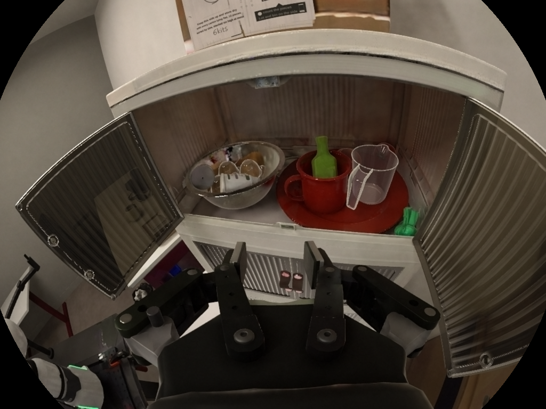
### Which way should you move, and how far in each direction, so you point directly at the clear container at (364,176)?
The move is 13.9 centimetres right and 5.0 centimetres up.

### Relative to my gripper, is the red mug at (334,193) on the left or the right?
Confirmed: right.

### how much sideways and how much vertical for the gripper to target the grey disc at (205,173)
I'd say 12.4 centimetres left and 5.0 centimetres up.

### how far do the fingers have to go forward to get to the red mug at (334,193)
Roughly 16.0 centimetres.

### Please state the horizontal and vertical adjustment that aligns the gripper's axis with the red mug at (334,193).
The in-plane displacement from the gripper axis to the red mug at (334,193) amounts to 9.4 centimetres right and 2.0 centimetres up.

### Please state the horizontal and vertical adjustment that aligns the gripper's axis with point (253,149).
Roughly 4.8 centimetres left and 9.6 centimetres up.

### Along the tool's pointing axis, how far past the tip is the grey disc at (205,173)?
20.5 centimetres or so.

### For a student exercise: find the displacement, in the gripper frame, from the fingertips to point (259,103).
Travel 3.5 centimetres left, 21.3 centimetres up and 34.0 centimetres forward.

